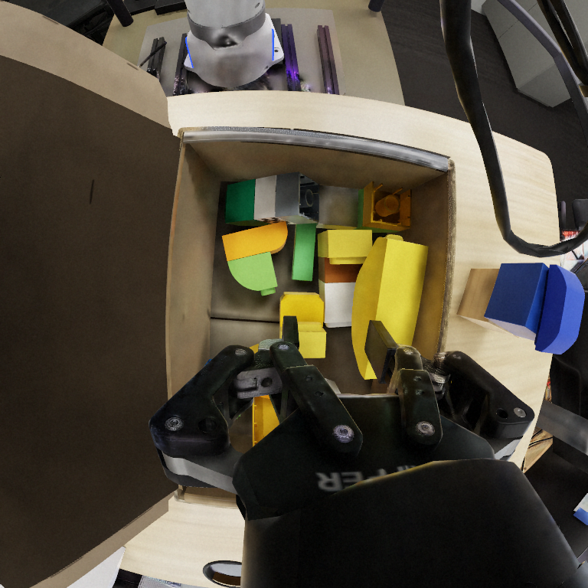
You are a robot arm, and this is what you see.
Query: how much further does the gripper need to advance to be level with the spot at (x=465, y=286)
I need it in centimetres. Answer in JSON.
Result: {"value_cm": 8.6}
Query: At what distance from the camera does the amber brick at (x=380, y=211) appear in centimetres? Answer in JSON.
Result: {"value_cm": 20.1}
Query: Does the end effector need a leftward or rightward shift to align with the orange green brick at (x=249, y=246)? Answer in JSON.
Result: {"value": "left"}
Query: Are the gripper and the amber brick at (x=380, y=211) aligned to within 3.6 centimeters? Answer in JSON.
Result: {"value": false}
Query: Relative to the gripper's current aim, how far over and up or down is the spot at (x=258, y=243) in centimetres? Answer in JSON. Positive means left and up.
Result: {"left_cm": 4.7, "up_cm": 4.5}
